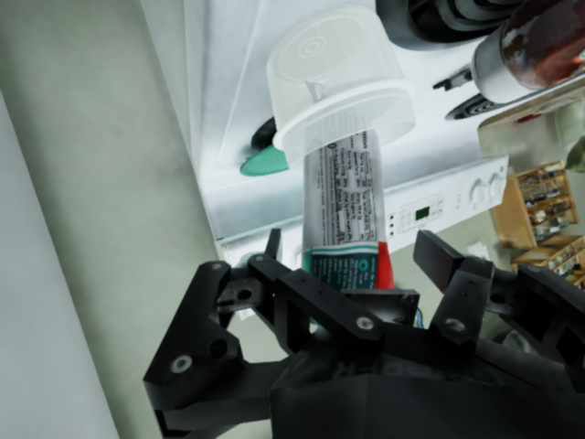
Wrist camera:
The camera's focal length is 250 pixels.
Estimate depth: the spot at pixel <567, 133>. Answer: 938 millimetres
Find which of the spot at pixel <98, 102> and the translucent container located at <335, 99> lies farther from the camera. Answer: the spot at pixel <98, 102>
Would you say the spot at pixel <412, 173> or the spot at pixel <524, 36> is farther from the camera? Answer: the spot at pixel <412, 173>
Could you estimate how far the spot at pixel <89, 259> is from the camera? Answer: 436 millimetres
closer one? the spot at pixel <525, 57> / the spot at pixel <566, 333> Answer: the spot at pixel <566, 333>
